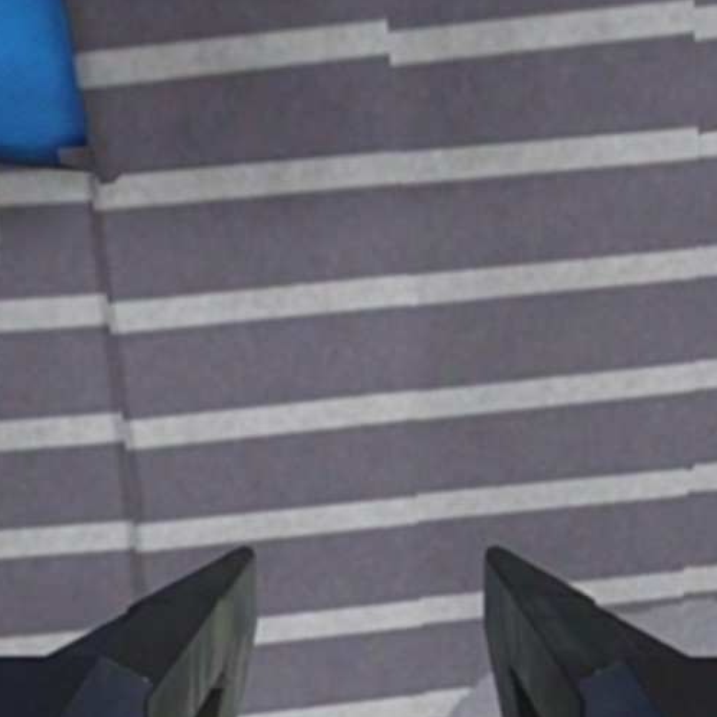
> Depth comparison between the surface at x=64, y=622 and the surface at x=220, y=55: which is farther?
the surface at x=64, y=622
> From the surface at x=635, y=183, how far is the surface at x=123, y=423, in centimeters?
12.1 centimeters
> Guess how far the surface at x=123, y=423 is from the lens. Give it in centimeters.
23.0 centimeters
> distance from camera to the surface at x=10, y=328, in centimeters?
22.2 centimeters
> How far away does the surface at x=610, y=143 sit from the point where this was shot, in centimeters?
22.1 centimeters
